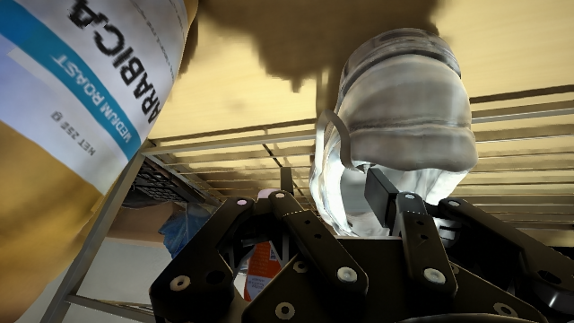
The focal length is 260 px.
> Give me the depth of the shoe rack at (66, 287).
About 291 millimeters.
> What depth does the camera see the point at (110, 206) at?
About 340 millimeters.
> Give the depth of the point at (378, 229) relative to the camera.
About 228 millimeters.
